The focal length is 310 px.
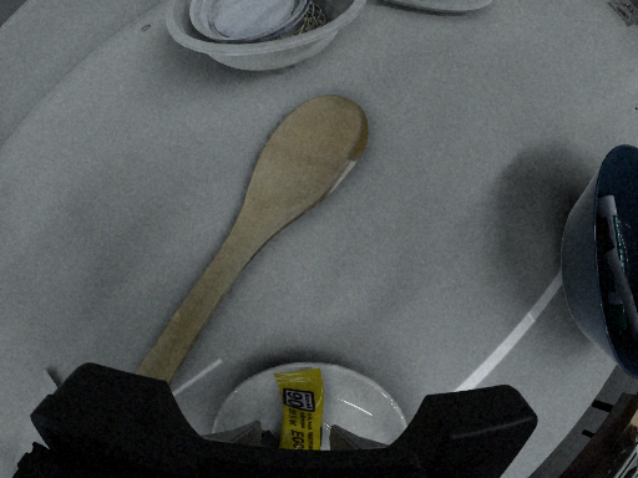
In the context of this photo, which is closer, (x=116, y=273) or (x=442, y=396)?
(x=442, y=396)

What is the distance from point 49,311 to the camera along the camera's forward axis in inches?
7.10

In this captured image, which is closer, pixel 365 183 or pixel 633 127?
pixel 365 183

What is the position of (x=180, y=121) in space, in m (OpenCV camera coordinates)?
(-0.107, -0.091, 0.208)

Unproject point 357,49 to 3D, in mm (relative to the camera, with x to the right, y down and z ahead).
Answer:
(32, -159, 220)

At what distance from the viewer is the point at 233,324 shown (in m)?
0.183

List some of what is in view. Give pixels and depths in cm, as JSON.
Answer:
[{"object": "felt pen", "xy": [616, 263], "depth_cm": 16.2}, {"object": "yellow sachet", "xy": [303, 416], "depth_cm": 15.6}, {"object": "wooden spoon", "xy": [319, 123], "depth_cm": 19.8}]

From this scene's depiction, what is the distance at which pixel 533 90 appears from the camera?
0.219m

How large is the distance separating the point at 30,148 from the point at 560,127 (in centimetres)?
52.8

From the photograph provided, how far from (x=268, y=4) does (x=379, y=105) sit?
0.119 metres

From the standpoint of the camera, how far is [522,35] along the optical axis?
23.3cm

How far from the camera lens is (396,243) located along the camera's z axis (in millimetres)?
192

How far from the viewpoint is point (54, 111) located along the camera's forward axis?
0.214 metres

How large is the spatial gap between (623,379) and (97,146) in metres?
2.147

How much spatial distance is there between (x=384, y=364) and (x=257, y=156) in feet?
0.529

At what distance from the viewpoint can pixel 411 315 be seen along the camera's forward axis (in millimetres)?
184

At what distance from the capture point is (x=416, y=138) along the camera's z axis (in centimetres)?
20.5
